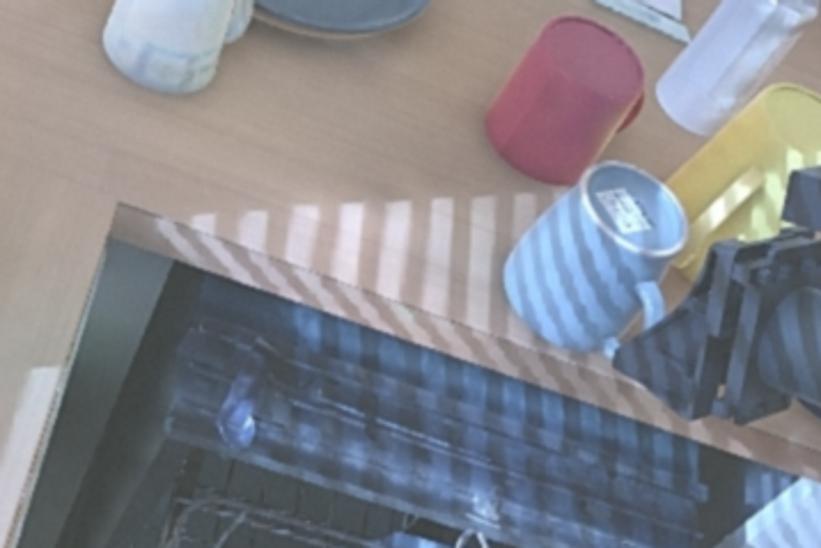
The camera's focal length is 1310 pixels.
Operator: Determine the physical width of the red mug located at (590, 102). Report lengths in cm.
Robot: 8.1cm
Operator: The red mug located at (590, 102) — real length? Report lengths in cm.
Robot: 11.5cm
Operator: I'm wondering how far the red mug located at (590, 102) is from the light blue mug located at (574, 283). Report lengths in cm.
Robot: 14.1cm
